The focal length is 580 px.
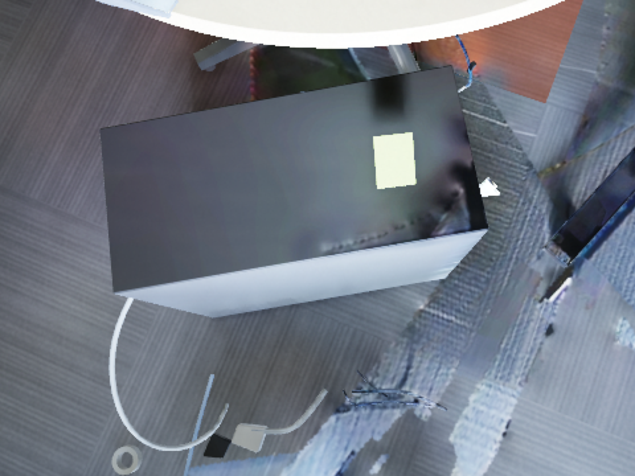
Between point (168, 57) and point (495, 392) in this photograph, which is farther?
point (168, 57)

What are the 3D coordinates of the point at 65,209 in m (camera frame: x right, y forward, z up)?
(-0.561, 1.321, 0.063)

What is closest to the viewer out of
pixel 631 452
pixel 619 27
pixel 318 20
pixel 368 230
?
pixel 318 20

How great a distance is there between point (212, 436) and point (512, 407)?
0.600 m

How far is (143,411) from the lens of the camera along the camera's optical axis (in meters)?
1.214

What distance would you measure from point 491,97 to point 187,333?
0.836 meters

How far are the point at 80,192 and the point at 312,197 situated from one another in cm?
76.6

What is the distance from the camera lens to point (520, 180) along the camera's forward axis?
4.046 ft

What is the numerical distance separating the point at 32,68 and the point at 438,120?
1.071m

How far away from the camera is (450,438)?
1.144 m

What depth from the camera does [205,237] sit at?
2.541ft

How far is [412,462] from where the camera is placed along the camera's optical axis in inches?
44.97

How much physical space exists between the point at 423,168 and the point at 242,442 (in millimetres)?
691

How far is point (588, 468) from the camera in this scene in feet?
3.634

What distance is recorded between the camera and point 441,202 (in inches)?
29.63

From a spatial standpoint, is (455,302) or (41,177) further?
(41,177)

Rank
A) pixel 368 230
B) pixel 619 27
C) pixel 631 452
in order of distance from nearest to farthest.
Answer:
pixel 368 230
pixel 631 452
pixel 619 27

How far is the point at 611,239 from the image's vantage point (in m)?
1.189

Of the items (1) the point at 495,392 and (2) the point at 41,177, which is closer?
(1) the point at 495,392

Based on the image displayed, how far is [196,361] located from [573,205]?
0.856 metres

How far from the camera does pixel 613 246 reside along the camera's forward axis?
1.186 m

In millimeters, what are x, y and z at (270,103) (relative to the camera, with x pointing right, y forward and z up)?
(-64, 804, 184)

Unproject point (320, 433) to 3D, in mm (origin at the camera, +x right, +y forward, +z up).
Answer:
(7, 1171, -391)
